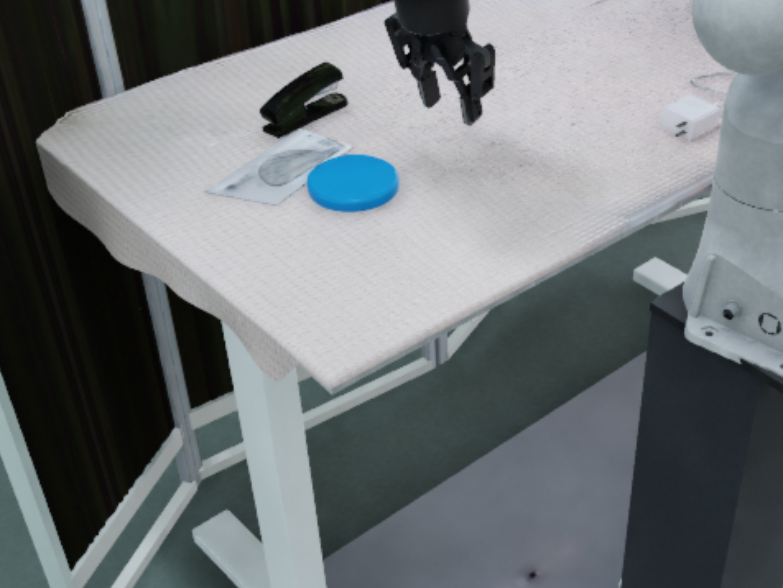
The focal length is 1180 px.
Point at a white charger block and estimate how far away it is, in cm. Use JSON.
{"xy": [703, 116], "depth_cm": 140.6}
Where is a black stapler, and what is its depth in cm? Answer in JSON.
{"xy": [283, 117], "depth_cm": 141.0}
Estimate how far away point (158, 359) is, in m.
1.814
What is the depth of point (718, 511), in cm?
124.2
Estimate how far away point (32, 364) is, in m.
1.498
